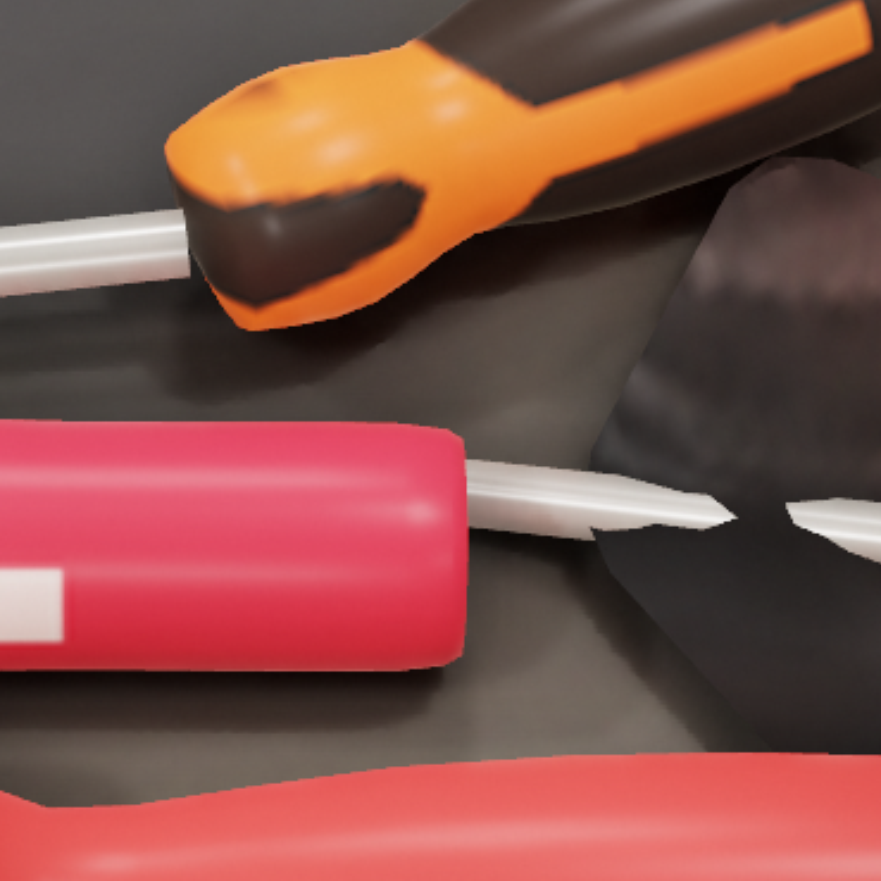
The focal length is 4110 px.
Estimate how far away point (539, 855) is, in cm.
35.9
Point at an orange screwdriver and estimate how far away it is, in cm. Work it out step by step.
Location: (584, 96)
Opposite edges: (284, 66), (367, 304)
Size in the image = sqrt((367 - 284)**2 + (304 - 66)**2) = 252 px
Actual size ~ 2.5 cm
Distance = focal length * actual size / size in the image = 4110 * 2.5 / 252 = 40.8 cm
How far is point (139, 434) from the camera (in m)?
0.39
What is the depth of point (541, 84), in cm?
40.4
